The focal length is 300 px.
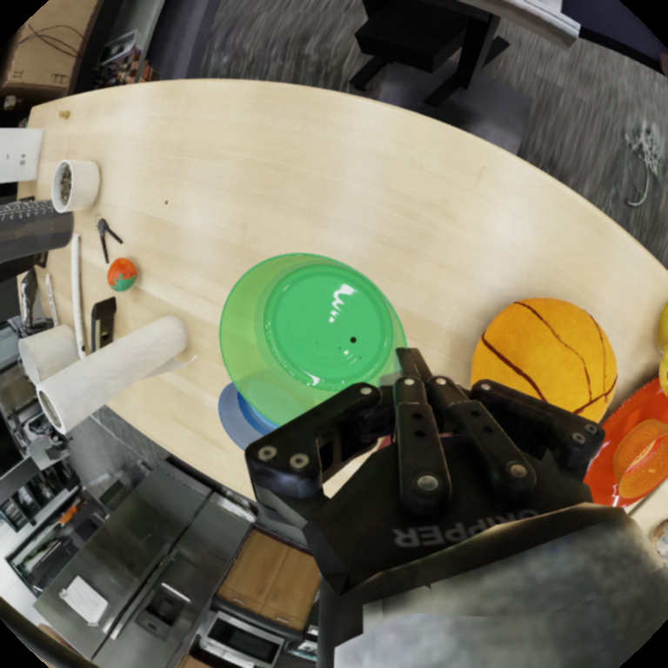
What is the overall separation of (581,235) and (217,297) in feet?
1.304

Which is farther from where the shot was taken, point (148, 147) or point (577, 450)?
point (148, 147)

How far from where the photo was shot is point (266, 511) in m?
0.083

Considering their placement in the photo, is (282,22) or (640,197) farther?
(282,22)

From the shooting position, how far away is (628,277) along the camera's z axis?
20.8cm

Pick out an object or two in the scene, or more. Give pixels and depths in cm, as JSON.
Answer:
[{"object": "white container", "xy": [84, 189], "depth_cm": 29.3}, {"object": "white hollow cylinder", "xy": [99, 370], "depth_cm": 23.3}, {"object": "orange bowl", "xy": [638, 472], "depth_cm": 25.0}]

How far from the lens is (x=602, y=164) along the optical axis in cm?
77.5

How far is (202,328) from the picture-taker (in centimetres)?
35.5

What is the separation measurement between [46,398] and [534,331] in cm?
43.6

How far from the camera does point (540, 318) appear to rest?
195 mm

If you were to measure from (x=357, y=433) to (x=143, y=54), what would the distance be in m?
1.657

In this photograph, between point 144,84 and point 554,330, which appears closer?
point 554,330

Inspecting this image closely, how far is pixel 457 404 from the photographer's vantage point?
0.309 ft

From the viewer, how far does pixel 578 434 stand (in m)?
0.074

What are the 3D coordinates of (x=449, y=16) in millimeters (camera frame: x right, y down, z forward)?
(313, -862, 449)

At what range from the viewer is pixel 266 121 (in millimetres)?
249

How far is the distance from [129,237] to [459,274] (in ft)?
1.364

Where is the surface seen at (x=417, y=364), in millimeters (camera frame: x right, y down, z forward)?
(40, 14, 140)
